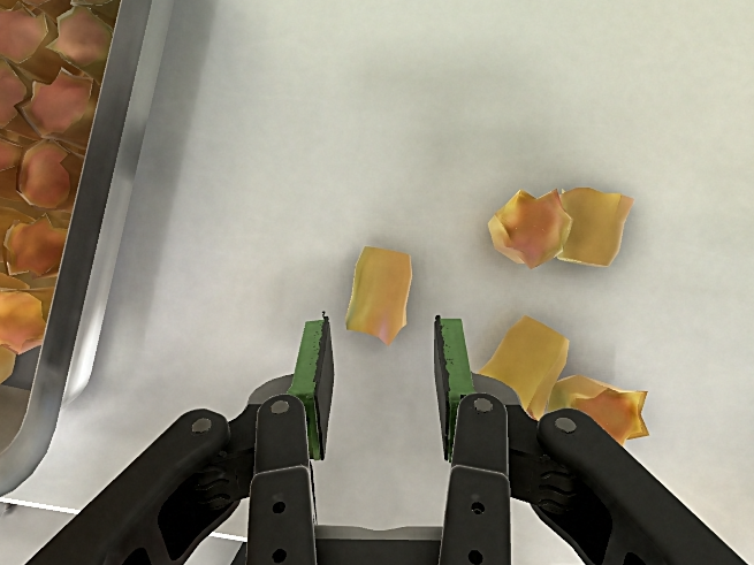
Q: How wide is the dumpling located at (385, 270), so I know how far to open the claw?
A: roughly 0.025 metres
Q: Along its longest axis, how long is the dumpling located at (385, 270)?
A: roughly 0.037 metres
